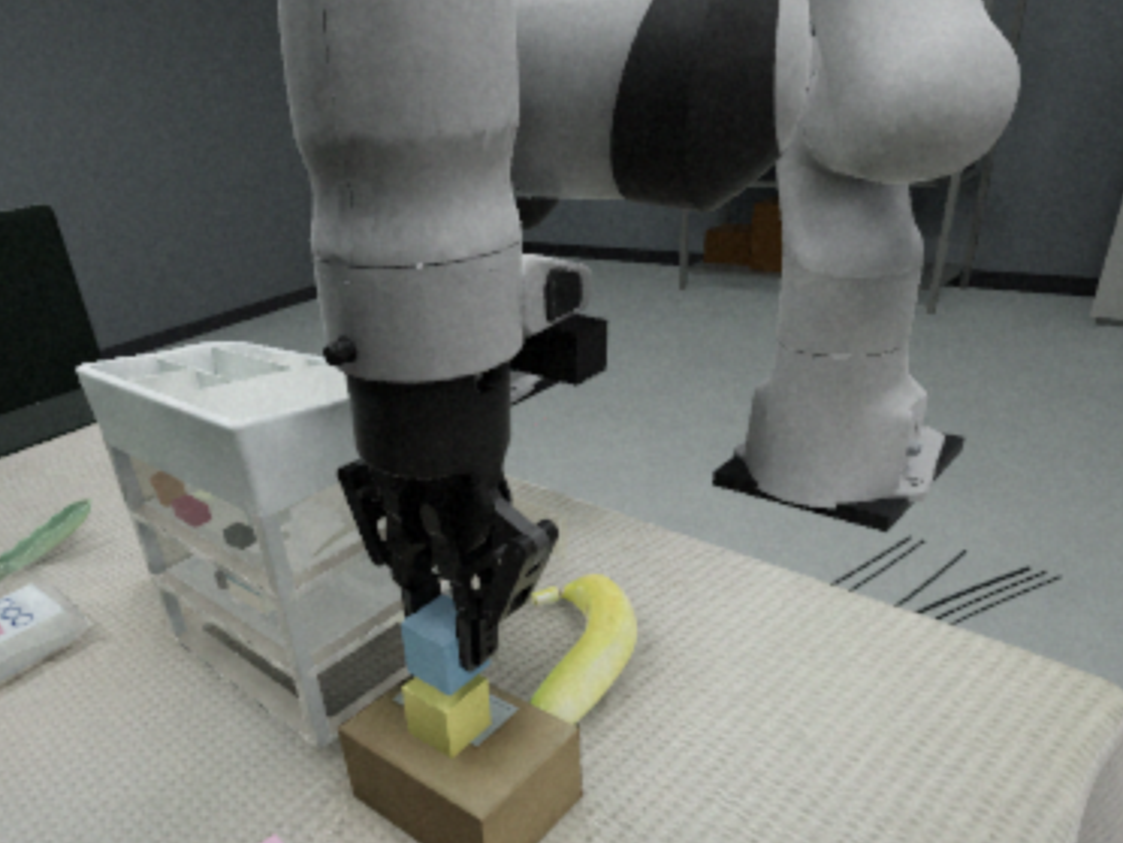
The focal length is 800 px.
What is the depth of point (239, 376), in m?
0.62
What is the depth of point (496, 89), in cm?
28.4
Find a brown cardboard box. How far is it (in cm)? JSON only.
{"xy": [493, 823], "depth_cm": 42.2}
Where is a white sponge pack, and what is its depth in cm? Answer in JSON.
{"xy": [19, 636], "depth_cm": 66.2}
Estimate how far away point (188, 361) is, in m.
0.62
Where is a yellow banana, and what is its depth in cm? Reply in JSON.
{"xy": [602, 614], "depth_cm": 59.5}
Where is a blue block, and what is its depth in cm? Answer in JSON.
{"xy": [433, 642], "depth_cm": 42.1}
